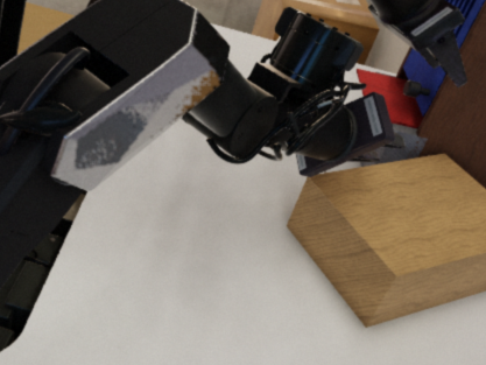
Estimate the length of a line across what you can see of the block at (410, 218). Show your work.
Real size ≈ 16.9 cm
Edges: (393, 162), (437, 306)
Size in the image = sqrt((437 - 393)^2 + (306 - 162)^2) = 151 px
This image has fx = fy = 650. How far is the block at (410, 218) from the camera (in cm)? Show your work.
Depth = focal length * real size / size in the image = 650 * 16.9 / 151 = 72.7 cm
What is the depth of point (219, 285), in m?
0.681
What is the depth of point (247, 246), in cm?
73.6
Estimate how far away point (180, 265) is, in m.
0.693
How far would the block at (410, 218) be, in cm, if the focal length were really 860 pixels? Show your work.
Depth = focal length * real size / size in the image = 860 * 16.9 / 151 = 96.3 cm
